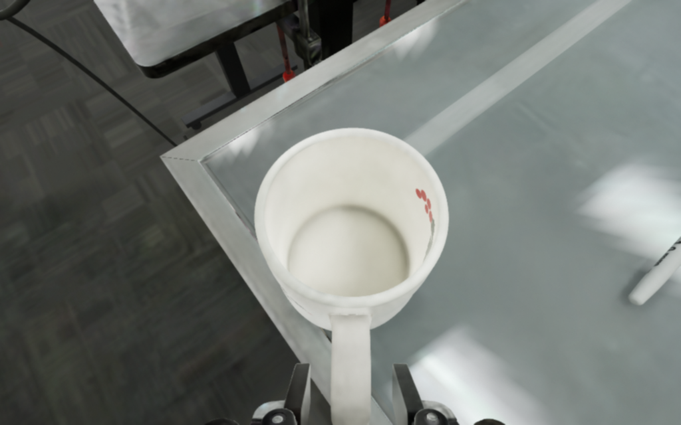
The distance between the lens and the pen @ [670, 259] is 23.4 cm.
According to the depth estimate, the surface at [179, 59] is 35.3 cm from the camera.
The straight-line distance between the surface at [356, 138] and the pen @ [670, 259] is 25.0 cm.
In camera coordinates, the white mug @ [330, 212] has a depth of 25.2 cm.
